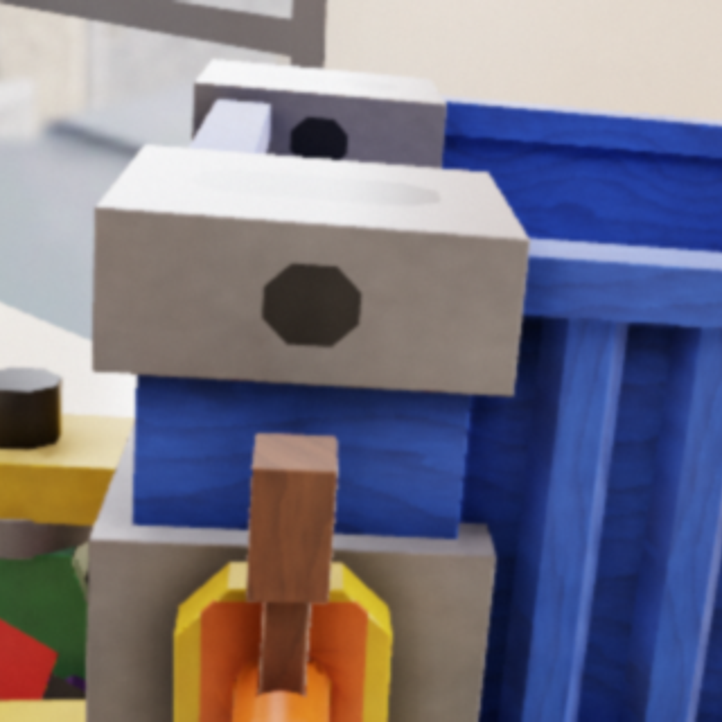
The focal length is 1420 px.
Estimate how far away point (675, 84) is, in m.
1.094
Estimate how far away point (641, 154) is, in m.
0.431
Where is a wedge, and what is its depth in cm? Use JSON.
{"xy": [289, 492], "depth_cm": 20.1}
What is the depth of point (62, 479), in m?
0.404
